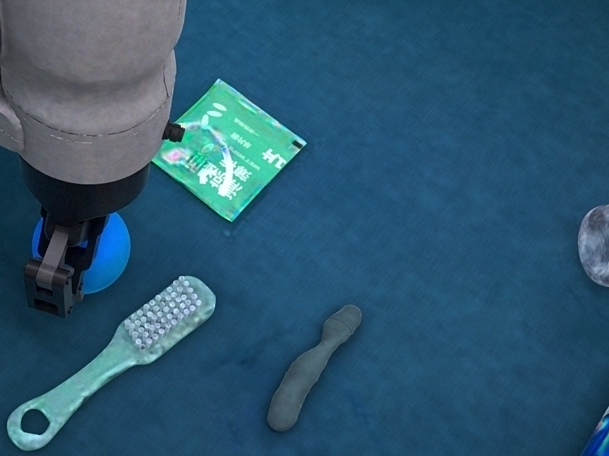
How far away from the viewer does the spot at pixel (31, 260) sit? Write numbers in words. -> sixty centimetres
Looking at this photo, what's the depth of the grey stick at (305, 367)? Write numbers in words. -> seventy-one centimetres
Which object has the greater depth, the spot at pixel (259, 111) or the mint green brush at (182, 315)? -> the spot at pixel (259, 111)
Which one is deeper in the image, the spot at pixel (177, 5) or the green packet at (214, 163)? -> the green packet at (214, 163)
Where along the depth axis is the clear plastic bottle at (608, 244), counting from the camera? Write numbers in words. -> seventy-eight centimetres
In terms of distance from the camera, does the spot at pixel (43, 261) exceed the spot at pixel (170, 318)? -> no
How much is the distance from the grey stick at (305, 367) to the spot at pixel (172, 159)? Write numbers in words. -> nineteen centimetres
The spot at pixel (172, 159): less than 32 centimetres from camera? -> no
